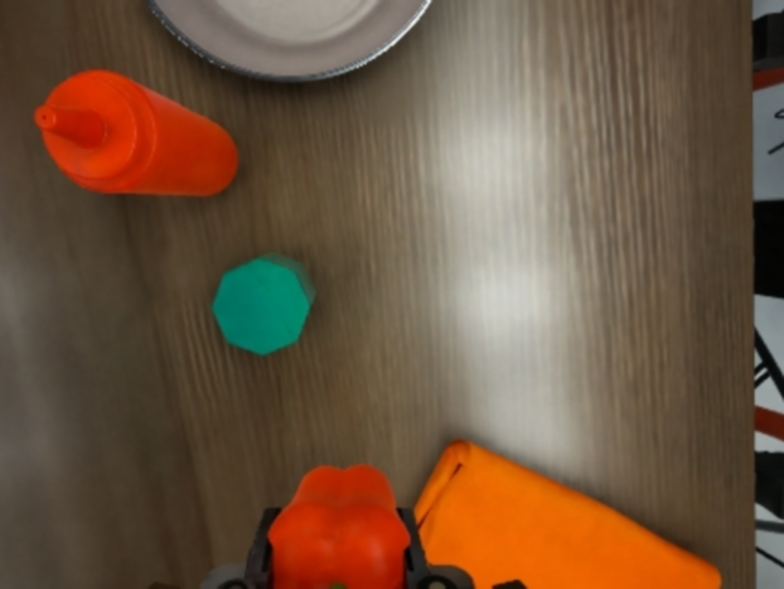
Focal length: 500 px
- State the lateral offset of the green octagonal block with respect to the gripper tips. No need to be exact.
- 3 cm left.
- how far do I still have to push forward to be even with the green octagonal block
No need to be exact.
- ~3 cm.
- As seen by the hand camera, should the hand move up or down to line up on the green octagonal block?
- Up.
